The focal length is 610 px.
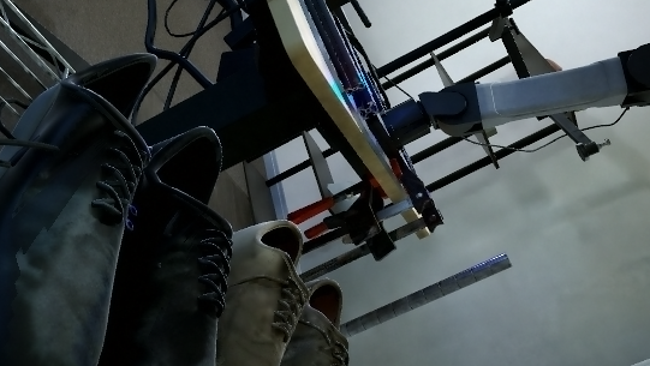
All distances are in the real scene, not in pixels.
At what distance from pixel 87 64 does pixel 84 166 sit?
1462 mm

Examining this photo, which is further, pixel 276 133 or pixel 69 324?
pixel 276 133

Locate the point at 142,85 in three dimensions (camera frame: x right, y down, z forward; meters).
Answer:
(-0.148, -0.079, 0.484)

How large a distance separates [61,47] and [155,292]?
1395 mm

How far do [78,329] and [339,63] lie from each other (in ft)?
1.844

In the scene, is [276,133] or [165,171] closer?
[165,171]

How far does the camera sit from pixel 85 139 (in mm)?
379

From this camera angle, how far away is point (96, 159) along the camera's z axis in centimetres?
37.8

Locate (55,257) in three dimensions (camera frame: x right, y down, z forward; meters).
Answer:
(-0.146, 0.041, 0.326)

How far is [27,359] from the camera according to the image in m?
0.288

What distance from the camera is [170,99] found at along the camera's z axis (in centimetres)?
109.5

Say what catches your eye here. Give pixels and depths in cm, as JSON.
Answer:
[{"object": "clamp", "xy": [381, 250], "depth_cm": 101.4}, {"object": "black shoe", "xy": [64, 202], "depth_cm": 35.0}]

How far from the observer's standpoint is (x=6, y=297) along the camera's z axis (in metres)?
0.298

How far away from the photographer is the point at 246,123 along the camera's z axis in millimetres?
848

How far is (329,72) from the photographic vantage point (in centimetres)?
79.0

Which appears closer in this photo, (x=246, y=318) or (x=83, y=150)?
(x=83, y=150)

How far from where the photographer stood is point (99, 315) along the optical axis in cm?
33.6

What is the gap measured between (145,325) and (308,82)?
0.388 metres
